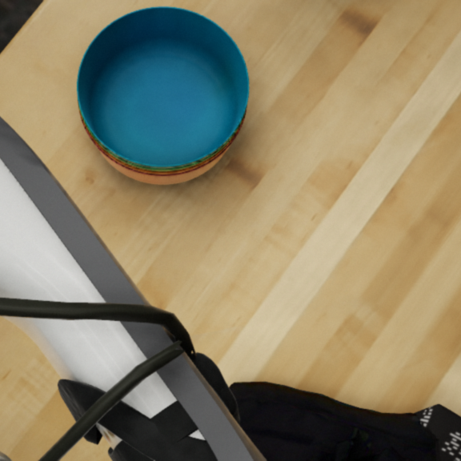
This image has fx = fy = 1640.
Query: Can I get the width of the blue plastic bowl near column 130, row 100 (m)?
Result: 0.117
